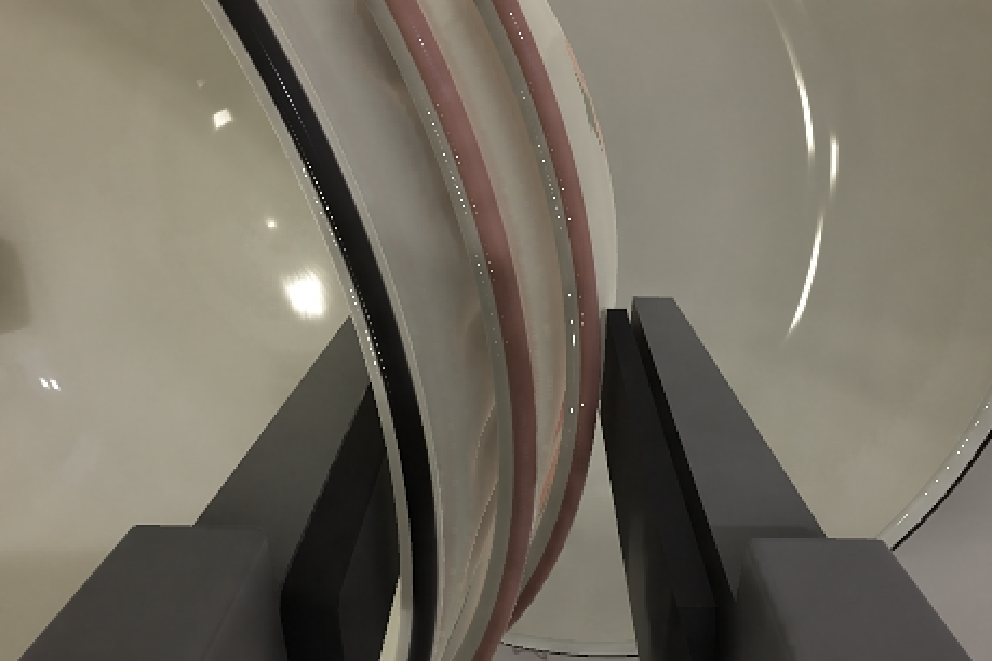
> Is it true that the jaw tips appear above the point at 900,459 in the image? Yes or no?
Yes.
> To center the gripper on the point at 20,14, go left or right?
Going by the photo, left.
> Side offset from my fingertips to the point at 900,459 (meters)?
Just about 0.064 m right.
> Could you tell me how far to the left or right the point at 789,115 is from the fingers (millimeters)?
That's 45 mm right.
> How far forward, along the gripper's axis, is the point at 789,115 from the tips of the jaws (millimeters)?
Looks like 69 mm.
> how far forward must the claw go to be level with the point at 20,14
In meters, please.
The point at 20,14 is 0.041 m ahead.
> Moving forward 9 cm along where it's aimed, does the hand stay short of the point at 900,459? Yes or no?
no
